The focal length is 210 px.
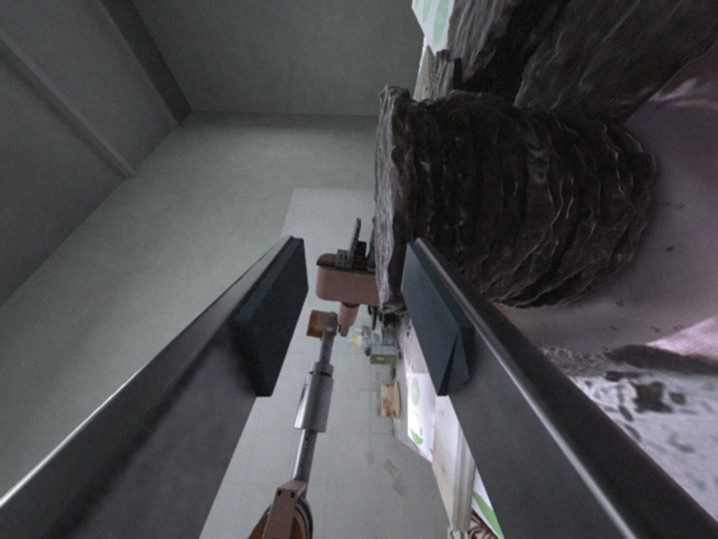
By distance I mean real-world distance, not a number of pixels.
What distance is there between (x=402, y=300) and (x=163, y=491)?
0.453ft

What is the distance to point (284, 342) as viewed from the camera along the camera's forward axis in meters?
0.055

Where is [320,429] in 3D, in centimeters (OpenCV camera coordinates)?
(-6.8, 28.0, 37.5)

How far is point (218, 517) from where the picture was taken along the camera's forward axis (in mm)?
975

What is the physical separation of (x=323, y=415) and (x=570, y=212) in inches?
17.51

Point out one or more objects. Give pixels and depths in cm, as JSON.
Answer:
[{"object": "dark seaweed disc", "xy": [393, 241], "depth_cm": 12.9}]

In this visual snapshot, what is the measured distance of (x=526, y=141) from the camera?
138 millimetres

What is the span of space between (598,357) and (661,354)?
43mm

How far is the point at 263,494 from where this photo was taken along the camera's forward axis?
39.99 inches

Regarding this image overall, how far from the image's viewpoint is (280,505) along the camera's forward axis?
0.252 m

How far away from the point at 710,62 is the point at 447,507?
0.514 m

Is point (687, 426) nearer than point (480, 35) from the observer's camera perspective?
Yes

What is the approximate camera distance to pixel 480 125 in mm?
142

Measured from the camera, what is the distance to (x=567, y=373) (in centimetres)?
21.4

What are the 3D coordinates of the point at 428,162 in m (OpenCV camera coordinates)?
(0.042, -0.065, 0.130)

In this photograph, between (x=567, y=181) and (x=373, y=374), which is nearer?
(x=567, y=181)

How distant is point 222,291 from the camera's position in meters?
1.580

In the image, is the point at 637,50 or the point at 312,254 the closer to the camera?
the point at 637,50
